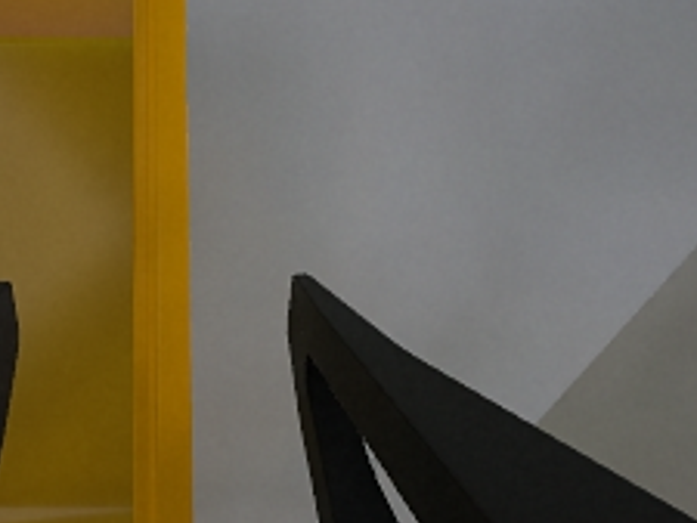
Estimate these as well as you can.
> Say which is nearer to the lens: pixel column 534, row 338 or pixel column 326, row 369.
pixel column 326, row 369
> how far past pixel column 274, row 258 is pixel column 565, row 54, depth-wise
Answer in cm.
around 3.7 centimetres
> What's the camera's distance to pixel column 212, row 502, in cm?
around 23.3 centimetres
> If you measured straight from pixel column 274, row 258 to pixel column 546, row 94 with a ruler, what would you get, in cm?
around 13.8 centimetres
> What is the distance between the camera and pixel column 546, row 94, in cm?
around 27.3 centimetres
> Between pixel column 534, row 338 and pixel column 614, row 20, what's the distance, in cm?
around 14.5 centimetres
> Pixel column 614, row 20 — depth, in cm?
around 28.3 centimetres
